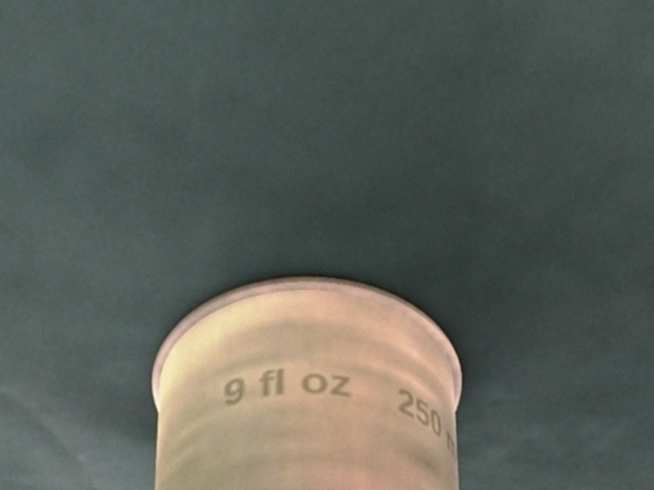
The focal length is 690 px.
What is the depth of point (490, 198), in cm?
13.4
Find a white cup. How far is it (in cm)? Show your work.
Location: (311, 405)
Edges: (155, 477), (457, 477)
Size in the image = 457 - 155 = 302 px
Real size ≈ 5.9 cm
Distance from the camera = focal length · real size / size in the image = 690 · 5.9 / 302 = 13.5 cm
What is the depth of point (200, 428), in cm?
13.2
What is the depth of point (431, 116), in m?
0.122
